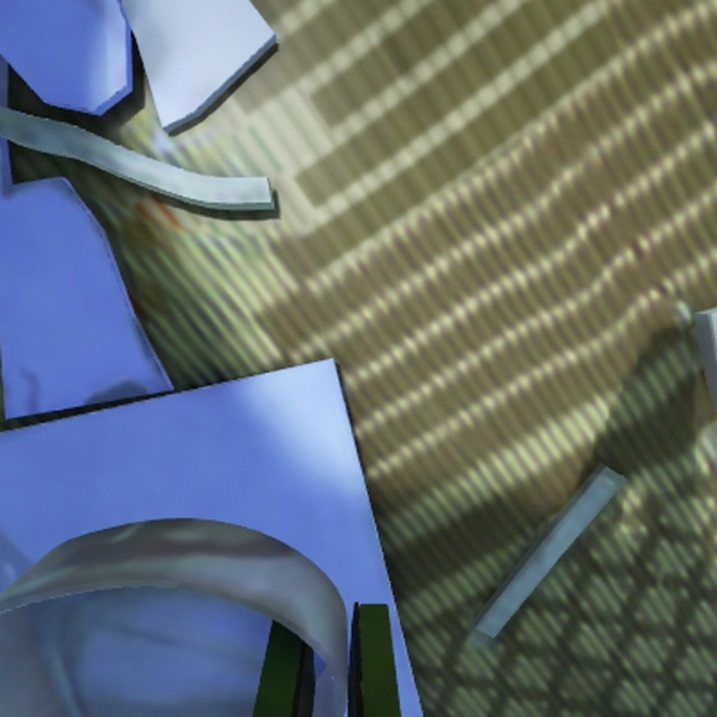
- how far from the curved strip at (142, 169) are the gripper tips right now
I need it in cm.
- 15 cm
